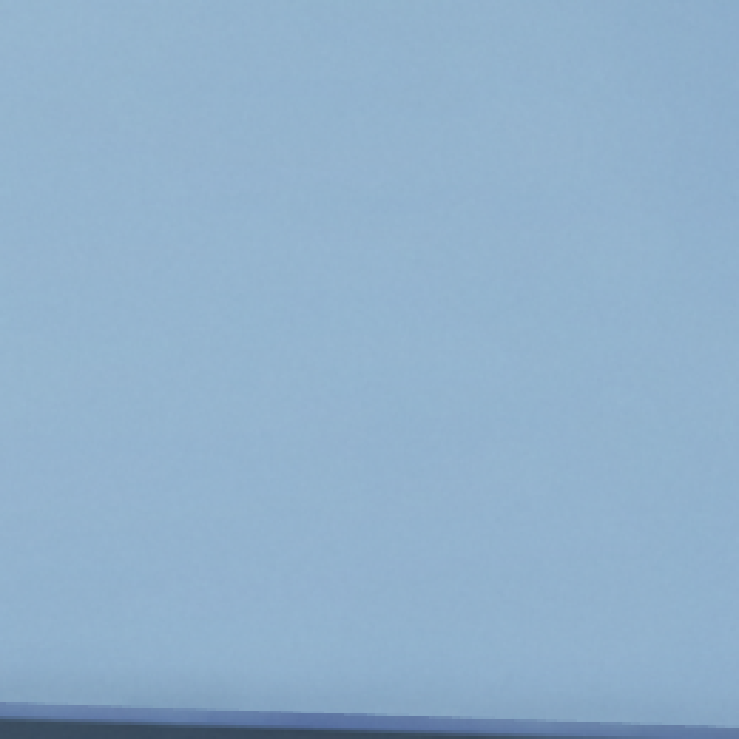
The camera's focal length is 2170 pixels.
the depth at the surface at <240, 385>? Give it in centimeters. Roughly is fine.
The surface at <240, 385> sits about 7 centimeters away.
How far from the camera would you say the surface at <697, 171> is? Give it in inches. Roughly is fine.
That's 3 inches.
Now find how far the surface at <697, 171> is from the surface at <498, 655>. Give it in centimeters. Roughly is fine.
About 2 centimeters, straight-line.
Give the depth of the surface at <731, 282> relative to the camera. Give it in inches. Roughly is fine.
The depth is 3 inches.
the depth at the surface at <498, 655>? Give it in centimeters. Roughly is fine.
Approximately 7 centimeters.
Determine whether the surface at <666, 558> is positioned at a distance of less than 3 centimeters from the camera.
no
